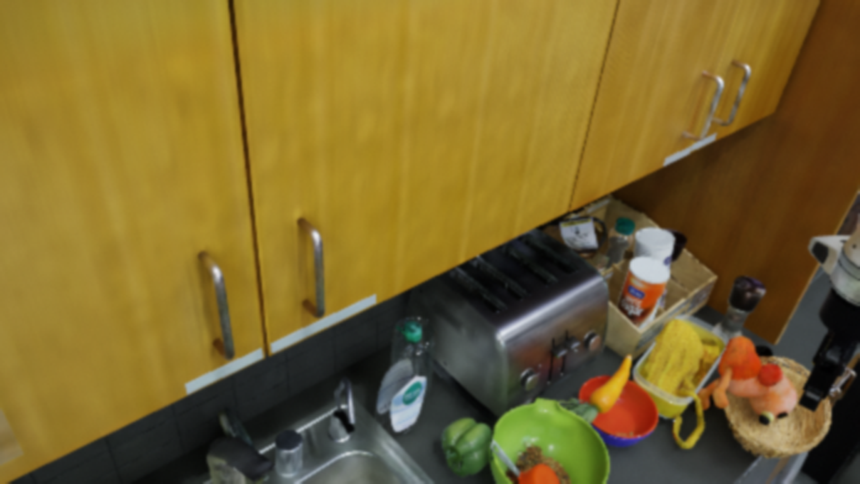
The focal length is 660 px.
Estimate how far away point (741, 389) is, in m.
1.18
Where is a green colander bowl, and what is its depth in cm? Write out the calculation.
Pixel: (575, 449)
Edge pixels: (499, 419), (609, 457)
Apparent size = √((609 - 499)² + (457 - 419)²) = 116 px
Actual size ≈ 18.3 cm
Depth = focal length · actual size / apparent size = 660 · 18.3 / 116 = 104.1 cm
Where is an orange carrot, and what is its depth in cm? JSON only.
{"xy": [602, 395], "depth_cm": 115.1}
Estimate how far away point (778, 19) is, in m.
1.04
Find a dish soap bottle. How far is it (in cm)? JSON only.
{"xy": [400, 384], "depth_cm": 105.7}
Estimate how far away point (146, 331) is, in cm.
53.0
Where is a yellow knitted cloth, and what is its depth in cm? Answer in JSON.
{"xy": [679, 363], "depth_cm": 123.5}
